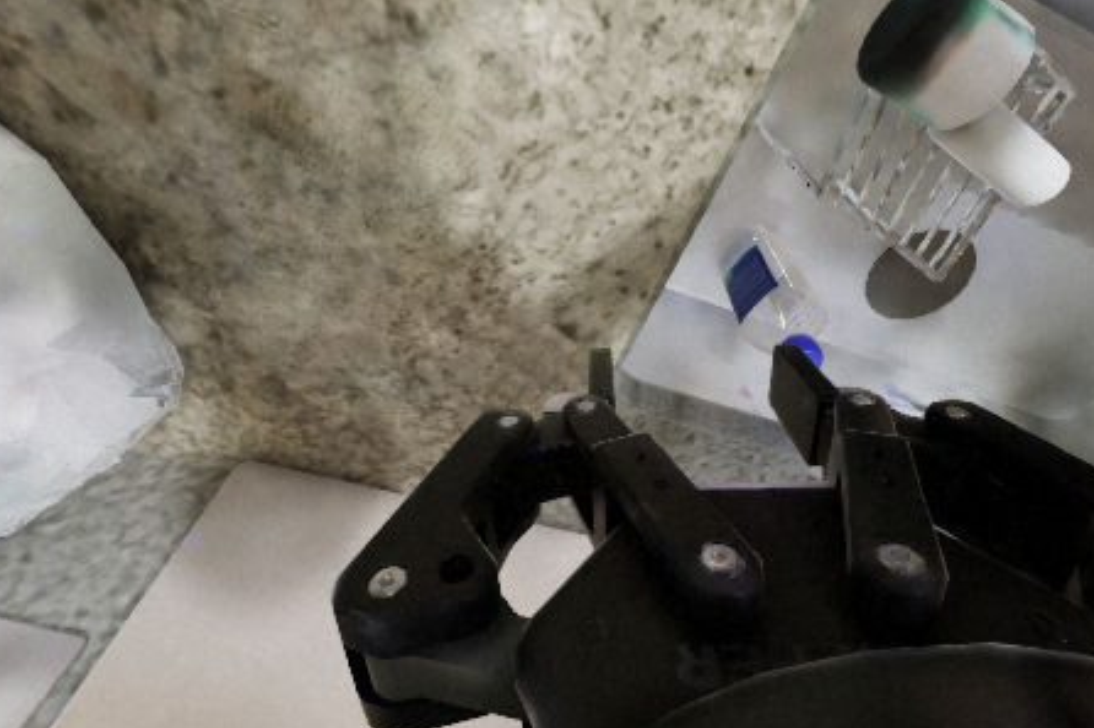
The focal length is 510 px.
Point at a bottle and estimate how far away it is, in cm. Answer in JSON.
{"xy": [751, 263], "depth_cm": 46.1}
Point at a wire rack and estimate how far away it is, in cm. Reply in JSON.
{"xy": [886, 234], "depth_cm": 32.3}
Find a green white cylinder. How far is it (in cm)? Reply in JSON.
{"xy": [970, 57], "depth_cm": 21.7}
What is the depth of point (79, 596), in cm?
32.6
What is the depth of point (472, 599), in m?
0.074
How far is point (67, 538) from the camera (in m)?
0.346
